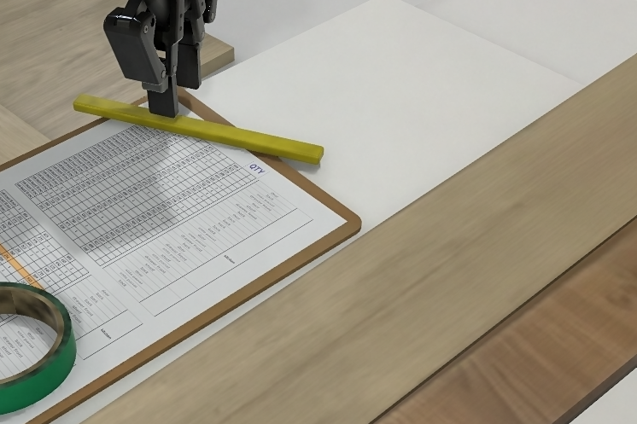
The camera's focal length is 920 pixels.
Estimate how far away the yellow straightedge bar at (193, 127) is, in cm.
74.3
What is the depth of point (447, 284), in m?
0.564
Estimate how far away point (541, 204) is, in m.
0.614
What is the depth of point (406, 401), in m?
0.501
